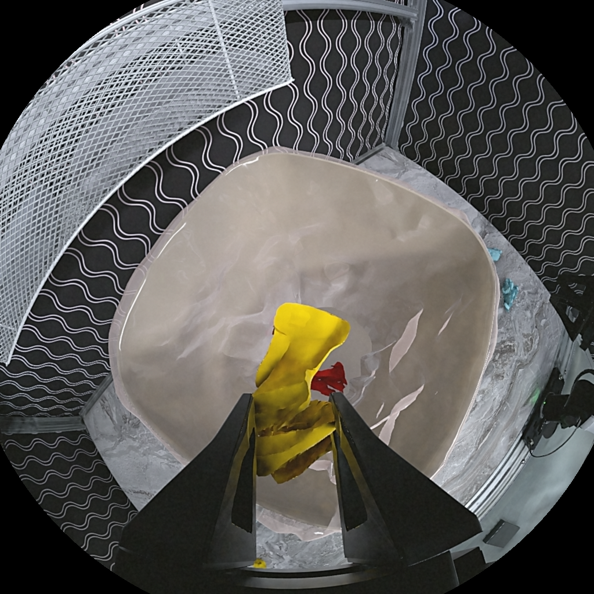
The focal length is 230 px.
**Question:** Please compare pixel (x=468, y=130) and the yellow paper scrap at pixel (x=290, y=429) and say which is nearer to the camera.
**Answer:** the yellow paper scrap at pixel (x=290, y=429)

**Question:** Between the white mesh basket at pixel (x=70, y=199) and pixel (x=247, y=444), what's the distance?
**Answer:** about 9.2 inches

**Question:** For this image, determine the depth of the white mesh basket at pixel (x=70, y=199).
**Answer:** about 4.5 inches

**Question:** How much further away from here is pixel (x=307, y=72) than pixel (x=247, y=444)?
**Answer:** about 6.8 inches

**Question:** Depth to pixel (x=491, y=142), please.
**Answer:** about 11.4 inches

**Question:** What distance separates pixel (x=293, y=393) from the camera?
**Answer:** about 3.3 inches

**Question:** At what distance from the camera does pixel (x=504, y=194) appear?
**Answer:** about 13.8 inches

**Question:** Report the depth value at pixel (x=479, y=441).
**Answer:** about 10.6 inches

